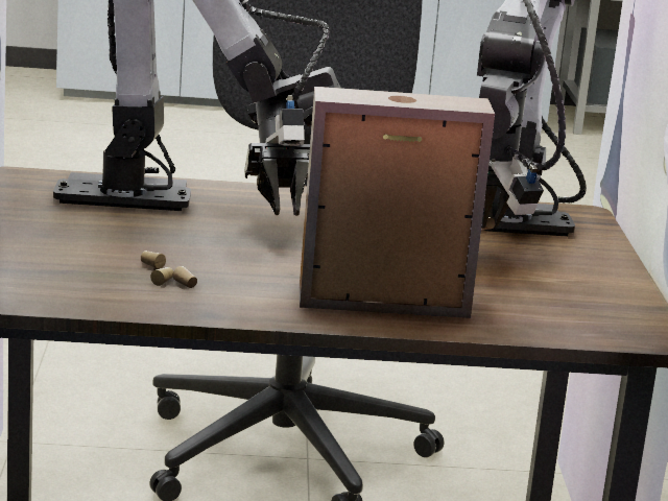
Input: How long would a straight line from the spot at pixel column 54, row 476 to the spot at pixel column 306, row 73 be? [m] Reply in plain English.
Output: Somewhere around 1.24 m.
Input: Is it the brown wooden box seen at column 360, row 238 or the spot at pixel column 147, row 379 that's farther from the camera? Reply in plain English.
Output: The spot at pixel column 147, row 379.
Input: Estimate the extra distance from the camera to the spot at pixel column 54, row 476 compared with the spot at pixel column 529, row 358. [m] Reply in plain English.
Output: Just about 1.10 m.
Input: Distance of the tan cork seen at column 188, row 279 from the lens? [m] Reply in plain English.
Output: Looks like 2.01 m.
